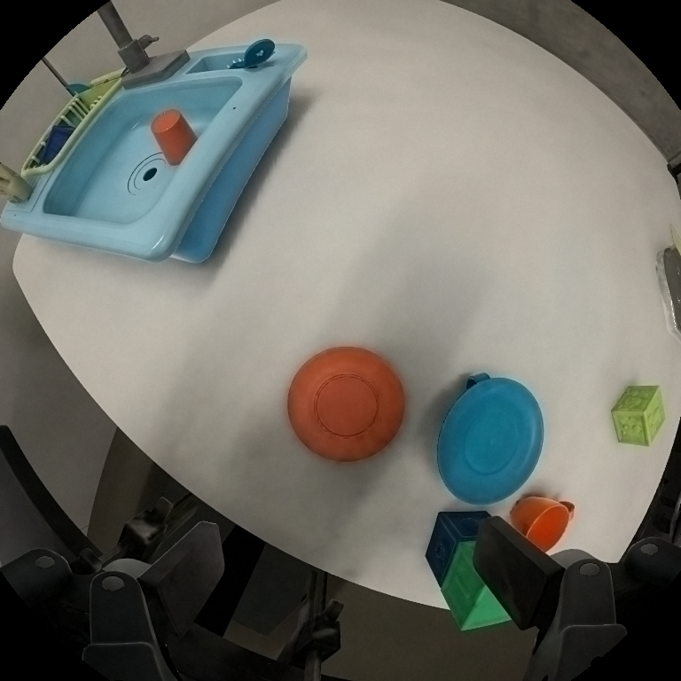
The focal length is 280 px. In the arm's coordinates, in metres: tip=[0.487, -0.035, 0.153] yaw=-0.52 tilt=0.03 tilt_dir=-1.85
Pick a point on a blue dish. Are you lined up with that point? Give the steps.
Blue dish: pixel (497, 432)
Going straight down, the gripper lands at: (343, 445)
Error right in the picture ≈ 0.116 m
Error up in the picture ≈ 0.011 m
Picture right, in the arm's axes = (cos(yaw), sin(yaw)) = (cos(-0.52), sin(-0.52)) = (0.868, -0.497)
Picture up, in the arm's axes = (-sin(yaw), cos(yaw)) = (0.497, 0.868)
Move = error right × picture right + error up × picture up = 0.116 × (0.868, -0.497) + 0.011 × (0.497, 0.868) = (0.106, -0.048) m
New position = tip + move = (0.487, -0.035) + (0.106, -0.048) = (0.593, -0.083) m
Distance to move = √(0.106² + (-0.048)²) = 0.116 m
Lined up (within 0.02 m)? 0.116 ≥ 0.02, so no
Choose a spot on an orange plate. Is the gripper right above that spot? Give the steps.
Orange plate: pixel (348, 418)
Going straight down, the gripper lands at: (343, 445)
Error right in the picture ≈ 0.005 m
Error up in the picture ≈ 0.022 m
Picture right, in the arm's axes = (cos(yaw), sin(yaw)) = (cos(-0.52), sin(-0.52)) = (0.868, -0.497)
Picture up, in the arm's axes = (-sin(yaw), cos(yaw)) = (0.497, 0.868)
Move = error right × picture right + error up × picture up = 0.005 × (0.868, -0.497) + 0.022 × (0.497, 0.868) = (0.015, 0.017) m
New position = tip + move = (0.487, -0.035) + (0.015, 0.017) = (0.502, -0.018) m
Distance to move = √(0.015² + 0.017²) = 0.023 m
Lined up (within 0.02 m)? 0.023 ≥ 0.02, so no
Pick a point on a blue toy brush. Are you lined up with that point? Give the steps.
Blue toy brush: pixel (266, 44)
Going straight down, the gripper lands at: (343, 445)
Error right in the picture ≈ -0.065 m
Error up in the picture ≈ 0.320 m
Picture right, in the arm's axes = (cos(yaw), sin(yaw)) = (cos(-0.52), sin(-0.52)) = (0.868, -0.497)
Picture up, in the arm's axes = (-sin(yaw), cos(yaw)) = (0.497, 0.868)
Move = error right × picture right + error up × picture up = -0.065 × (0.868, -0.497) + 0.320 × (0.497, 0.868) = (0.103, 0.310) m
New position = tip + move = (0.487, -0.035) + (0.103, 0.310) = (0.590, 0.275) m
Distance to move = √(0.103² + 0.310²) = 0.327 m
Lined up (within 0.02 m)? 0.327 ≥ 0.02, so no
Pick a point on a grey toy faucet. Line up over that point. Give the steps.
Grey toy faucet: pixel (170, 67)
Going straight down, the gripper lands at: (343, 445)
Error right in the picture ≈ -0.182 m
Error up in the picture ≈ 0.364 m
Picture right, in the arm's axes = (cos(yaw), sin(yaw)) = (cos(-0.52), sin(-0.52)) = (0.868, -0.497)
Picture up, in the arm's axes = (-sin(yaw), cos(yaw)) = (0.497, 0.868)
Move = error right × picture right + error up × picture up = -0.182 × (0.868, -0.497) + 0.364 × (0.497, 0.868) = (0.023, 0.406) m
New position = tip + move = (0.487, -0.035) + (0.023, 0.406) = (0.510, 0.371) m
Distance to move = √(0.023² + 0.406²) = 0.407 m
Lined up before moving (within 0.02 m)? 0.407 ≥ 0.02, so no
